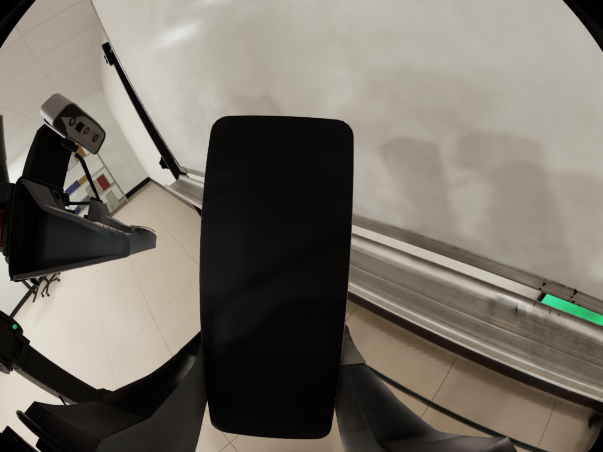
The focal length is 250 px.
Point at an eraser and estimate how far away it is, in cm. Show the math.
Pixel: (268, 190)
Edges: (199, 272), (348, 280)
Size in the image = sqrt((348 - 199)^2 + (280 - 272)^2) = 149 px
Real size: about 4.8 cm
Distance from the camera = focal length * real size / size in the image = 250 * 4.8 / 149 = 8.1 cm
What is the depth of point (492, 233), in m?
0.176
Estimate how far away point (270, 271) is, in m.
0.077
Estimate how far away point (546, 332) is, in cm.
14.7
